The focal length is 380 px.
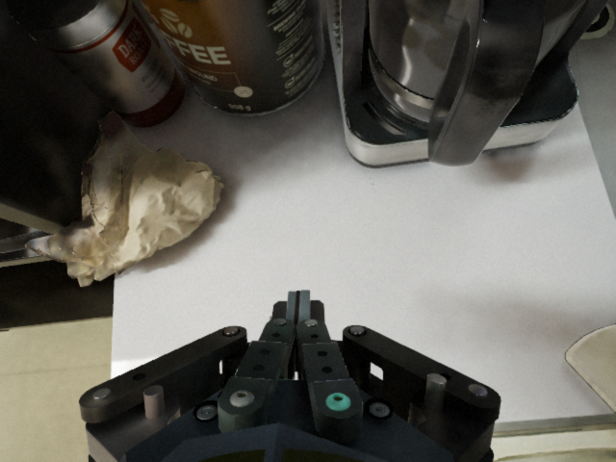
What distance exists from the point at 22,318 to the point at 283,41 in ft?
4.333

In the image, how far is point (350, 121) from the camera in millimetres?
347

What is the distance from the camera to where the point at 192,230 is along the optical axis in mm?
366

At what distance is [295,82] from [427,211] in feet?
0.608

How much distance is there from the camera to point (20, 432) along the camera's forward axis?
1.181m

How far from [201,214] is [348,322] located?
0.170m

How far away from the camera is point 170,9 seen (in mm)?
287

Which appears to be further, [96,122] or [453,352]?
[96,122]

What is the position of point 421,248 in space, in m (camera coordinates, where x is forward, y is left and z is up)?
(0.362, -0.106, -0.017)

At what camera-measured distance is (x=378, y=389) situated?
14.6cm

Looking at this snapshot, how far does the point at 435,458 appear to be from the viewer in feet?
0.305

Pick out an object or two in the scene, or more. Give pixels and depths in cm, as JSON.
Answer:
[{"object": "silver cylindrical container", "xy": [122, 64], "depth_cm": 33.9}]

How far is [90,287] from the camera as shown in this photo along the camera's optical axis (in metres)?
1.217

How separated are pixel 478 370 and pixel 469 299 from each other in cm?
6.0

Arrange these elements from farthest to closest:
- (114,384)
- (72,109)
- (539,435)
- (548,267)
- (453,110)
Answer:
(72,109) > (548,267) > (539,435) > (453,110) > (114,384)

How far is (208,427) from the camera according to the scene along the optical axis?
0.338 ft

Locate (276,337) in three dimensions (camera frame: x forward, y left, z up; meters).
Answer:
(0.145, 0.012, -0.040)
